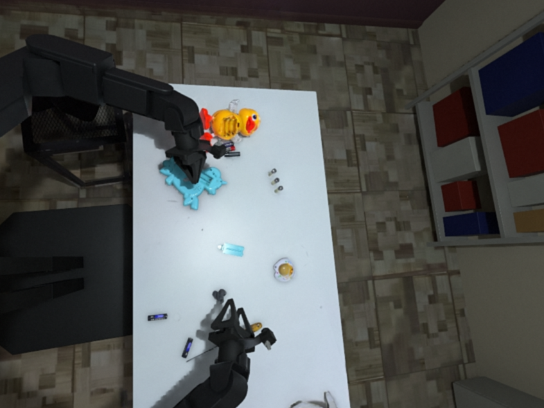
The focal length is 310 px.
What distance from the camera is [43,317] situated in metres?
1.281

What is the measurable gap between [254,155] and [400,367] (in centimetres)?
176.5

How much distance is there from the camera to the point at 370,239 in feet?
6.820

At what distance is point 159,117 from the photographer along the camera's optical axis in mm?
694

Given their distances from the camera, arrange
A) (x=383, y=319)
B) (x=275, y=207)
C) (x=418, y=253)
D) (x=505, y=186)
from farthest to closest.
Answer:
1. (x=418, y=253)
2. (x=383, y=319)
3. (x=505, y=186)
4. (x=275, y=207)

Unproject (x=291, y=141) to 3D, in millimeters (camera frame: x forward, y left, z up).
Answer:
(1013, -63, 207)

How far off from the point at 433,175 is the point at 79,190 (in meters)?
2.218

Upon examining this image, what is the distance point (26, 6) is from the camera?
5.588ft

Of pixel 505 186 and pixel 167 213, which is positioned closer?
pixel 167 213

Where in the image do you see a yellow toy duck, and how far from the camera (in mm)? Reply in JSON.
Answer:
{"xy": [223, 126], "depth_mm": 899}

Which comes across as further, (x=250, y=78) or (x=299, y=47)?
(x=299, y=47)

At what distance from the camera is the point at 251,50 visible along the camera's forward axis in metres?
2.066

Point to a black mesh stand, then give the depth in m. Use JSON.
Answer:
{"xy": [43, 151], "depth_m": 1.060}

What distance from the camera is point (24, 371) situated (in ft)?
4.710

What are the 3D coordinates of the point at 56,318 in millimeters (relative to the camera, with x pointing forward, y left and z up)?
(1294, 944, -499)

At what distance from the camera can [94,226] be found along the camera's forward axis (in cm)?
139.6

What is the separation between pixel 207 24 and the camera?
2008 millimetres

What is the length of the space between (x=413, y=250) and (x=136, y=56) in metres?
2.189

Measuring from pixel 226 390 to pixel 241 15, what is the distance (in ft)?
7.217
